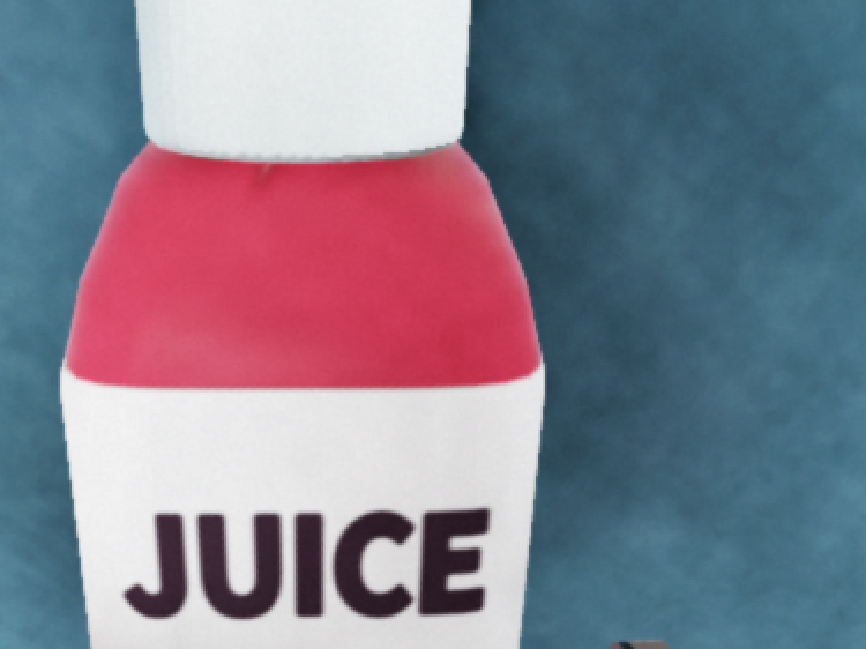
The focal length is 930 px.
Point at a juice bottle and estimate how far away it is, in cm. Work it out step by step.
Pixel: (319, 315)
Edges: (69, 472), (535, 472)
Size in pixels = 535 - 69 = 466 px
Physical size ≈ 5.3 cm
Distance = focal length * physical size / size in pixels = 930 * 5.3 / 466 = 10.6 cm
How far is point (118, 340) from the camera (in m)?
0.099
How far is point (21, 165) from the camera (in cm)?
14.5
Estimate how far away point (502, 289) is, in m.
0.102
